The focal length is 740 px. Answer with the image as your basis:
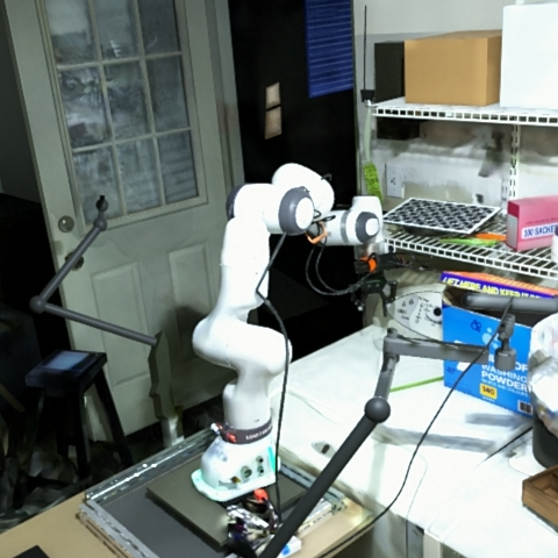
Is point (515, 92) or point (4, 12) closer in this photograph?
point (515, 92)

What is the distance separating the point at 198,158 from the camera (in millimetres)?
3143

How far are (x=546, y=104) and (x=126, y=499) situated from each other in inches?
55.46

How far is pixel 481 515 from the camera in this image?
1.546 metres

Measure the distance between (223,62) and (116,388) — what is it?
4.750 feet

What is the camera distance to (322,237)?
1.973 m

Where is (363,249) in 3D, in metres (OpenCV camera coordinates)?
(0.236, -0.083, 2.102)

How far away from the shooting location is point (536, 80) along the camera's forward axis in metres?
1.823

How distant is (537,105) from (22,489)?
235.2 centimetres

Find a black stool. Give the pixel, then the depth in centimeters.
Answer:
(78, 386), 268.4 centimeters

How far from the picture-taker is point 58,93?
8.878ft

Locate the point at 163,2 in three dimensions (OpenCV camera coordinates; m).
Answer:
(-0.451, -1.072, 2.925)

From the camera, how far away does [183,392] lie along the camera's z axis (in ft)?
11.046

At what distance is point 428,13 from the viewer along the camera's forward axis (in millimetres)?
2302

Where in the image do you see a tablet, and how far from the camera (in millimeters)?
(71, 364), 2794 millimeters

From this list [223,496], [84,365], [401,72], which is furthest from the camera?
[84,365]

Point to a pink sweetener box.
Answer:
[526,213]

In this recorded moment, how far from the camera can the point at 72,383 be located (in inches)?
105.70

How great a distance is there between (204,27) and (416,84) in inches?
50.45

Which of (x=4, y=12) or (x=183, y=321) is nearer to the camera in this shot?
(x=4, y=12)
